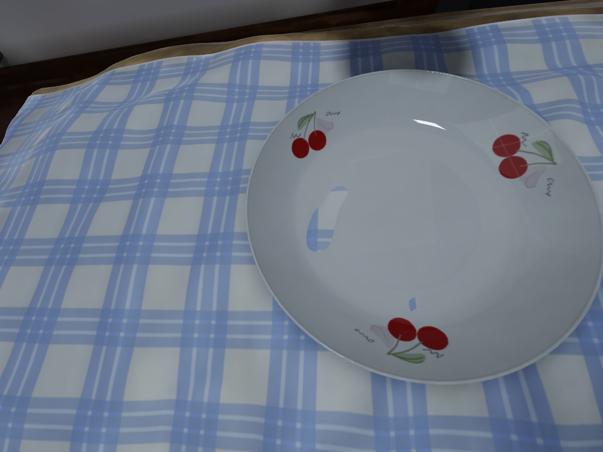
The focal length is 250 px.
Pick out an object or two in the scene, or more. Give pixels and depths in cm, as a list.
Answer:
- white cherry plate (481,218): 15.8 cm

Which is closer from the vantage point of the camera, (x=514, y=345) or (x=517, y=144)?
(x=514, y=345)

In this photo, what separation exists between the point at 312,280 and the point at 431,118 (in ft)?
0.474

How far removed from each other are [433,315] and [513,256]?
0.059m

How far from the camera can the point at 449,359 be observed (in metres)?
0.118

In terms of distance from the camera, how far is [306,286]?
14.5 centimetres

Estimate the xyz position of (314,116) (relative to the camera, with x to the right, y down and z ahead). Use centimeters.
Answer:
(1.0, -7.9, 17.7)

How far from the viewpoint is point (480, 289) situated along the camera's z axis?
0.464 ft

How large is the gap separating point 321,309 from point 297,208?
0.069 m

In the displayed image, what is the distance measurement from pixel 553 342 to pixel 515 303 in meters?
0.024

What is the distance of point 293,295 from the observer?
0.444ft

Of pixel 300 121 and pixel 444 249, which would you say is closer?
pixel 444 249

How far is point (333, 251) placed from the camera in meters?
0.160

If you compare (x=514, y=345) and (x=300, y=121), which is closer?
(x=514, y=345)

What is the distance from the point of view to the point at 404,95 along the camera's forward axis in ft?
0.584

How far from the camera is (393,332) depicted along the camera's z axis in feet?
0.439

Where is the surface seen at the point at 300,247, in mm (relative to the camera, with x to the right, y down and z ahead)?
(-1, 14, 160)

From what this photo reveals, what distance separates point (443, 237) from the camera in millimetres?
156
